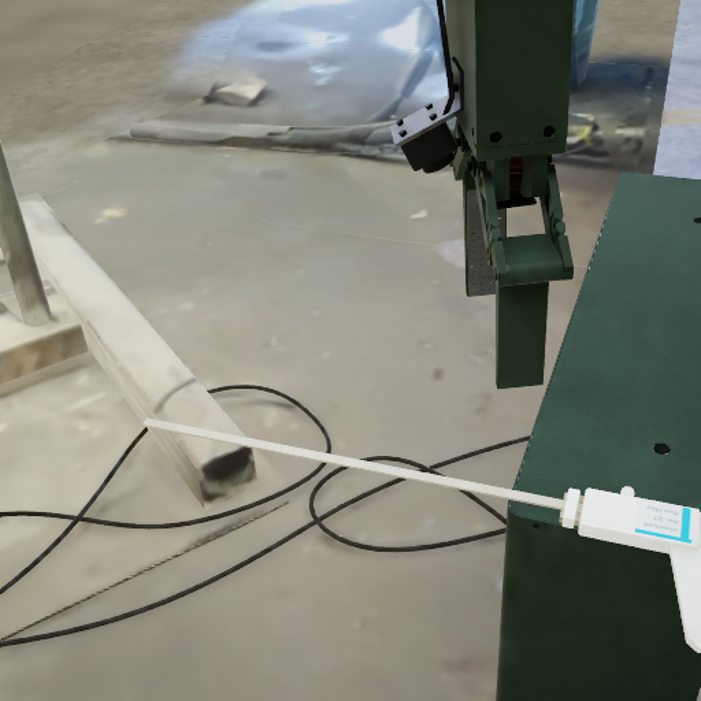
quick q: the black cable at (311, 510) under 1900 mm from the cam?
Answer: yes
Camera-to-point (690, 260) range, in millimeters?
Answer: 887
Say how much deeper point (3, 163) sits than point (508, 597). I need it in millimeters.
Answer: 515
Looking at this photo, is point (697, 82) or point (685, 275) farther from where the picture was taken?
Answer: point (697, 82)
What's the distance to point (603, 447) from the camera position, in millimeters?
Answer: 682
